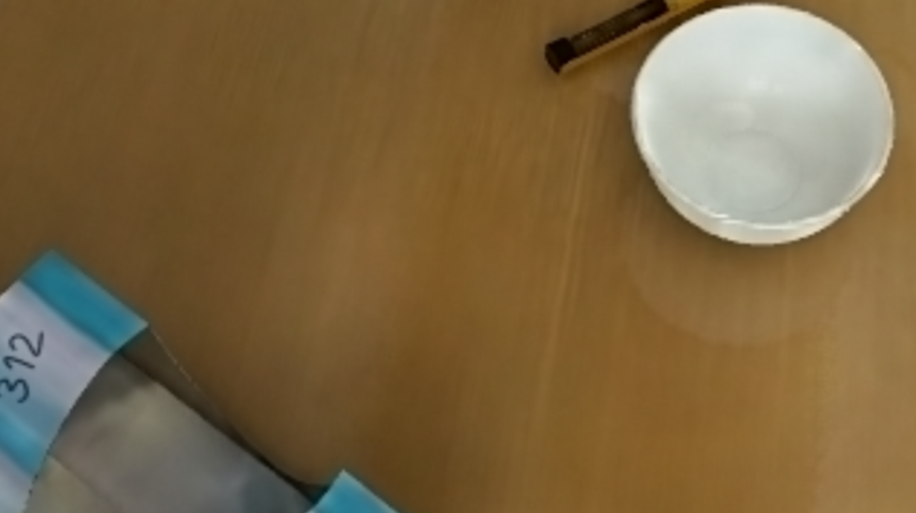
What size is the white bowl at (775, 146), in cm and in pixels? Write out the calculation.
Real span ≈ 12.6 cm
Edge pixels: (672, 31), (849, 208)
Apparent span = sqrt((849 - 672)^2 + (208 - 31)^2) = 250 px
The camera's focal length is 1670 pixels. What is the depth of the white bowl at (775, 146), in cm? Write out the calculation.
Depth = focal length * real span / apparent span = 1670 * 12.6 / 250 = 84.2 cm
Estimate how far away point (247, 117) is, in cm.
85.5
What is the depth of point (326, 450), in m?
0.766
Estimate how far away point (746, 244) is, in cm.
83.4
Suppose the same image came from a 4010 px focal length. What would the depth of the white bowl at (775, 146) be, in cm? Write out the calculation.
Depth = focal length * real span / apparent span = 4010 * 12.6 / 250 = 202.1 cm
